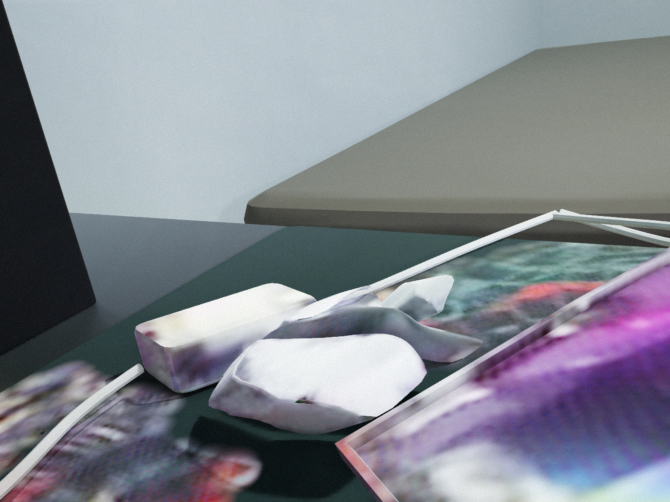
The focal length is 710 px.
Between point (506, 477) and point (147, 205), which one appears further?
point (147, 205)

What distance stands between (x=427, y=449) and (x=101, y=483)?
144 mm

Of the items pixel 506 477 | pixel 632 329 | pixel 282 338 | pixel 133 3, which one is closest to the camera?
pixel 506 477

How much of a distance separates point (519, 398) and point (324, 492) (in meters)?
0.08

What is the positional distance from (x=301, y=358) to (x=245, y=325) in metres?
0.07

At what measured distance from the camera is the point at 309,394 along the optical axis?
0.25 meters

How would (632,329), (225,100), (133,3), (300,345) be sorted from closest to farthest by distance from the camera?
(632,329)
(300,345)
(133,3)
(225,100)

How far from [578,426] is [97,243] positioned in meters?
0.49

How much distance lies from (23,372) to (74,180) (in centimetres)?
81.5

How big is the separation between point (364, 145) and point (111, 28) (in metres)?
0.63

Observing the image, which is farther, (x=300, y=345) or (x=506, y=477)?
(x=300, y=345)

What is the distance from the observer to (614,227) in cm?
44.7

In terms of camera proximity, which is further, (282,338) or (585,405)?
(282,338)

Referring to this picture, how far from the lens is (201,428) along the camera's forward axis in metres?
0.30

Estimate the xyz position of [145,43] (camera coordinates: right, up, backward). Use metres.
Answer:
(-0.332, 0.364, -1.241)

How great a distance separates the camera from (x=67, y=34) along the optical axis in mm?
1116

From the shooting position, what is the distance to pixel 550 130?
1464 mm

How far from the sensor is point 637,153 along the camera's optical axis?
118.4 cm

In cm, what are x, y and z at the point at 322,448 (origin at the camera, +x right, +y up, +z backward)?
(-0.5, -7.7, -27.7)

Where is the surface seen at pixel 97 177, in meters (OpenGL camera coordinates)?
(-0.394, 0.122, -1.179)

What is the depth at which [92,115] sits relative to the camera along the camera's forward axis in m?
1.16

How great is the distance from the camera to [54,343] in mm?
417

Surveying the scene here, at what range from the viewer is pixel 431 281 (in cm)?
29.7
